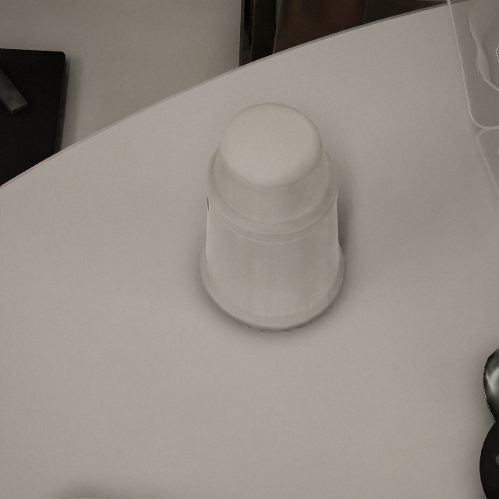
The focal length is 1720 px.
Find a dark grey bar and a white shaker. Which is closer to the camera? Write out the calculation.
Dark grey bar: pixel (8, 88), depth ≈ 99.9 cm
White shaker: pixel (261, 216), depth ≈ 49.2 cm
Compare the depths: 49.2 < 99.9
Closer: white shaker
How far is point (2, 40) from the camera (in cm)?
105.5
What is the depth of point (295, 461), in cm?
51.5
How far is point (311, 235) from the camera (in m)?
0.502
